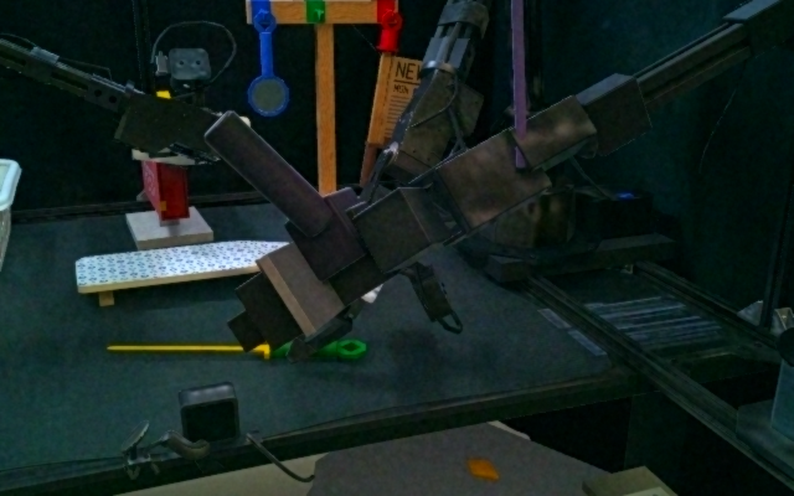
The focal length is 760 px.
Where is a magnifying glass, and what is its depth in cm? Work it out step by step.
Position in the image: (269, 103)
Endpoints: (268, 11), (268, 116)
Span in the image = 116 - 11 = 105 px
Physical span ≈ 15.5 cm
Depth = focal length × physical span / span in the image = 760 × 15.5 / 105 = 112.2 cm
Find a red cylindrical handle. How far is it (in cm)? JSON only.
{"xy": [388, 39], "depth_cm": 118.4}
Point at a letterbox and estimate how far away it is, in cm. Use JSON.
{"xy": [161, 189], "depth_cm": 108.1}
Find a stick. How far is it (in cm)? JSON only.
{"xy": [369, 164], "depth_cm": 124.4}
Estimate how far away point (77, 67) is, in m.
1.203
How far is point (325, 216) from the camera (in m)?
0.447
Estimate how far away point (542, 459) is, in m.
0.877
